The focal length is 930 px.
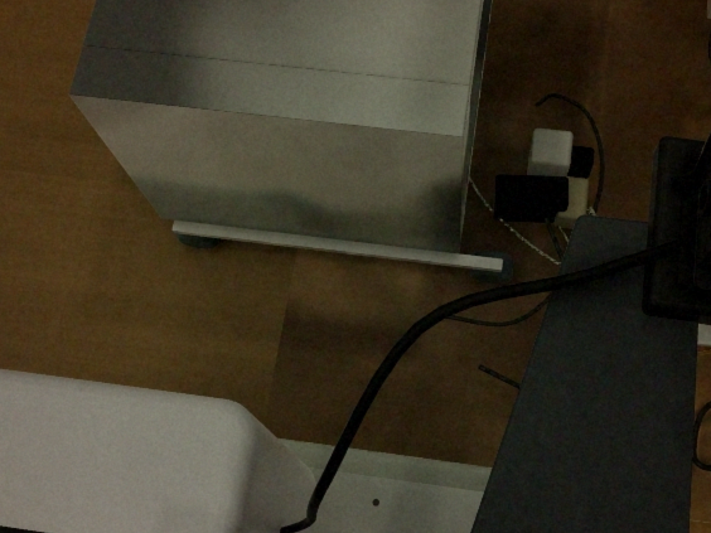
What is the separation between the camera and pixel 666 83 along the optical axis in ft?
4.912

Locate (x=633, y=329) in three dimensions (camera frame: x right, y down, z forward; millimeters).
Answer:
(139, 32, 458)

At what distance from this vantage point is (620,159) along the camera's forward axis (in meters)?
1.460

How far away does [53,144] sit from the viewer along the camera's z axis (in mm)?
1561

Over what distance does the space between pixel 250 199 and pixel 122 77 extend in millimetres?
275

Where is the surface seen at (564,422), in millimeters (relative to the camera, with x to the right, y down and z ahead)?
(101, 76, 446)

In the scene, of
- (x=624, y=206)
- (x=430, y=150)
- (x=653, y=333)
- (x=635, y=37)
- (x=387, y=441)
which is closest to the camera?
(x=653, y=333)

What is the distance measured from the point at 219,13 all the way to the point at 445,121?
0.301 m

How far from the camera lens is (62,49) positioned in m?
1.622

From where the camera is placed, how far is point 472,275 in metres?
1.388

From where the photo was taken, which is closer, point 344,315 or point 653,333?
point 653,333

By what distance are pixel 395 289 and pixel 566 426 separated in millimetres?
978

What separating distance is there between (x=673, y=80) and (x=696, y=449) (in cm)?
60.3

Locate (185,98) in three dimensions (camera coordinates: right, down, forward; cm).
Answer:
(-19.1, -19.0, 106.6)

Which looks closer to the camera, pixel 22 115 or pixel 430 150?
pixel 430 150

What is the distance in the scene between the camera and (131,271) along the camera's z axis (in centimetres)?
147.1

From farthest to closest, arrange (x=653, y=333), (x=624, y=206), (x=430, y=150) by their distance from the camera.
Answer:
(x=624, y=206) > (x=430, y=150) > (x=653, y=333)

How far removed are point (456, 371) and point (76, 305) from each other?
596mm

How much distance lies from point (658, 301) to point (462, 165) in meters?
0.655

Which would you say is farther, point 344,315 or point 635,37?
point 635,37

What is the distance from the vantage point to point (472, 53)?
1.053 m

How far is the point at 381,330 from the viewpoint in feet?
4.597

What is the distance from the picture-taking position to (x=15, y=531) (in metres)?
0.185
